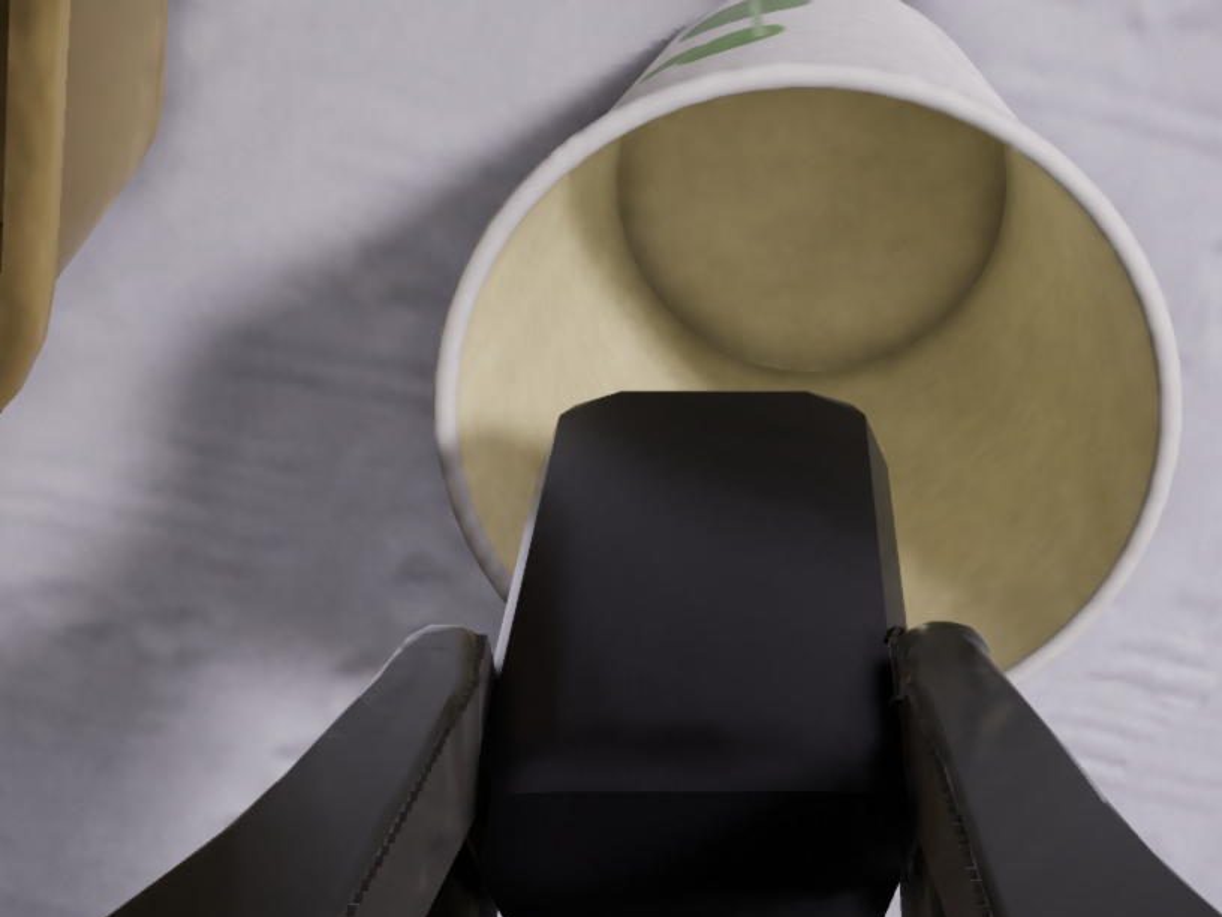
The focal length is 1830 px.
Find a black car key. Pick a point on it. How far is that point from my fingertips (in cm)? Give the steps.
Where the fingertips would meet: at (701, 686), depth ≈ 12.8 cm
Black car key: at (749, 788), depth ≈ 11.0 cm
Forward = object depth - fingertip depth = 11.0 - 12.8 = -1.8 cm
Right of the fingertips ≈ 0.4 cm
Down from the fingertips ≈ 0.5 cm
Straight-line distance = √(forward² + right² + down²) = √((-1.8)² + 0.4² + 0.5²) = 1.9 cm
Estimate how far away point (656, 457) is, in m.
0.144
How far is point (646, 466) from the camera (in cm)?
14.3
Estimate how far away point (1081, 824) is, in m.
0.094
